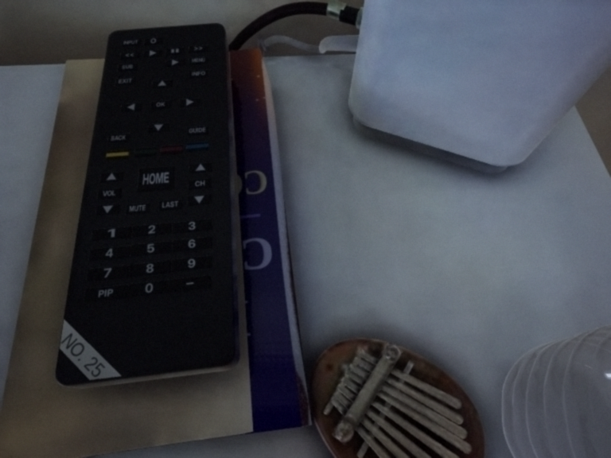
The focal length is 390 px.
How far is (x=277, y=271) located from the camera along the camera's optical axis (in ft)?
0.532

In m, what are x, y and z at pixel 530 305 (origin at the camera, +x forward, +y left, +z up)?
(0.189, -0.108, -0.037)

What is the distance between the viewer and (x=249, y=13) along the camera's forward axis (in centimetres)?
28.0

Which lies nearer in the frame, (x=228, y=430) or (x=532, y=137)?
(x=228, y=430)

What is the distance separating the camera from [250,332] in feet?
0.497

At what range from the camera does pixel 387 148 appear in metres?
0.227

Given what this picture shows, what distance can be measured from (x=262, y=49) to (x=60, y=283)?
0.639 ft

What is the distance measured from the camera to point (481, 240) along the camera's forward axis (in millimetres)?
203

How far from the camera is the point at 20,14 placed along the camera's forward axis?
0.275 meters

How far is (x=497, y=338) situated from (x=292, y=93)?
0.583 ft

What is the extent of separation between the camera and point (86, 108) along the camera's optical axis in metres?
0.197

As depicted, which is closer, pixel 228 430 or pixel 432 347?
pixel 228 430

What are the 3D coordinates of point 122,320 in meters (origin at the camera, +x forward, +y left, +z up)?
(0.128, 0.060, -0.030)

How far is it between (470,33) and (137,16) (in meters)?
0.236

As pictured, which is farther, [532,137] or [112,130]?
[532,137]

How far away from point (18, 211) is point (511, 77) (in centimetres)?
24.2

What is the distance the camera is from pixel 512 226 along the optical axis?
20.7cm
